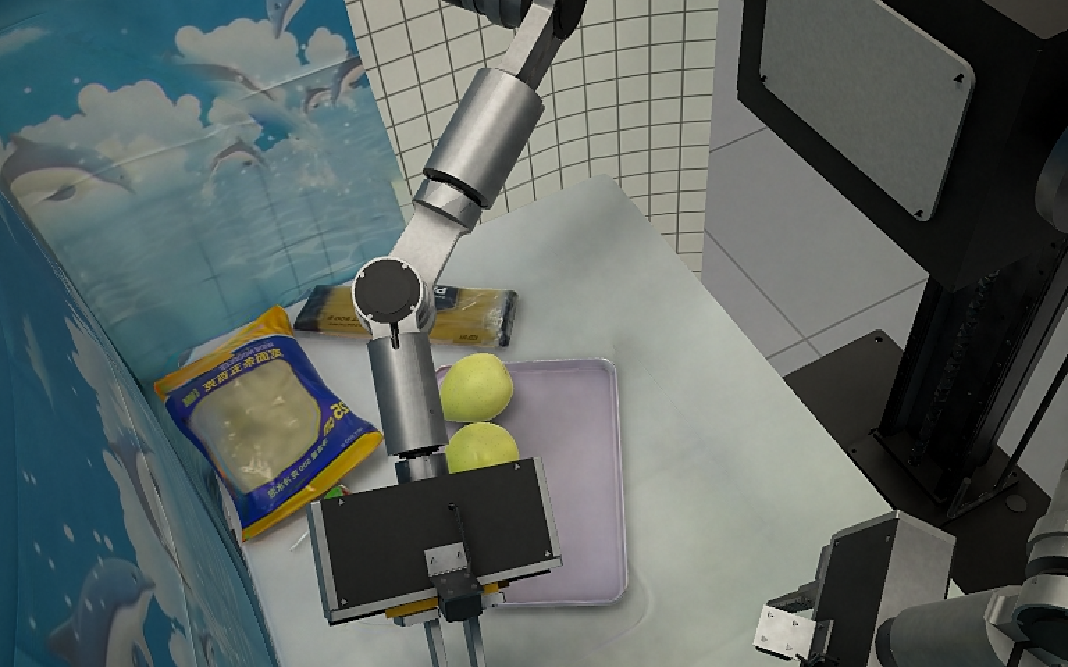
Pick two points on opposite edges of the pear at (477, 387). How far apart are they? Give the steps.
True size ≈ 7.9 cm
Edges: (441, 387), (513, 387)
Apparent size = 513 - 441 = 72 px
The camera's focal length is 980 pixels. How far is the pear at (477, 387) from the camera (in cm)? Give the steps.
Depth = focal length × true size / apparent size = 980 × 7.9 / 72 = 107.5 cm
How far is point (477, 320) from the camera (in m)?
1.163
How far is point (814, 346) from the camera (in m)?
2.041
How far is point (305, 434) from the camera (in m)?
1.071
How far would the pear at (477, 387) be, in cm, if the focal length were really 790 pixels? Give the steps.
Depth = focal length × true size / apparent size = 790 × 7.9 / 72 = 86.7 cm
